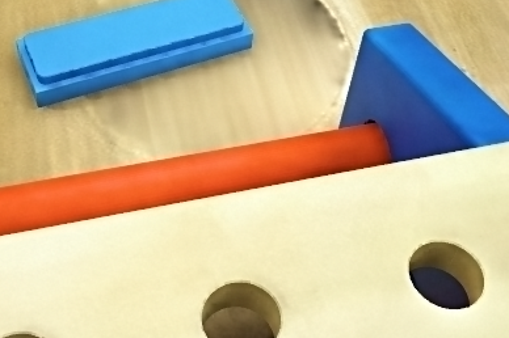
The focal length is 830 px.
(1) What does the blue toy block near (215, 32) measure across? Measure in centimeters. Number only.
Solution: 3.2
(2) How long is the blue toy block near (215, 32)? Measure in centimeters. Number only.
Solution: 9.4
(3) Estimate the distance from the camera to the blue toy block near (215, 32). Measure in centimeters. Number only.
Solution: 35.1
